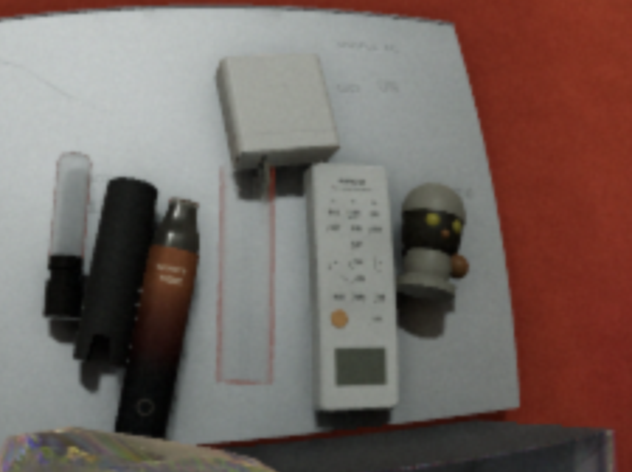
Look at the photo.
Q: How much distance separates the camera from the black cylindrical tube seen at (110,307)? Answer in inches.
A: 10.2 inches
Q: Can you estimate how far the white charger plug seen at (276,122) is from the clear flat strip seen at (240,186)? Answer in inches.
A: 1.6 inches
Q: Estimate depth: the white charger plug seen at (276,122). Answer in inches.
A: 11.9 inches
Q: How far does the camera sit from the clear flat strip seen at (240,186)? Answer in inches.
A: 11.4 inches
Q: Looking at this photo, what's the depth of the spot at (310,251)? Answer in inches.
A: 12.5 inches
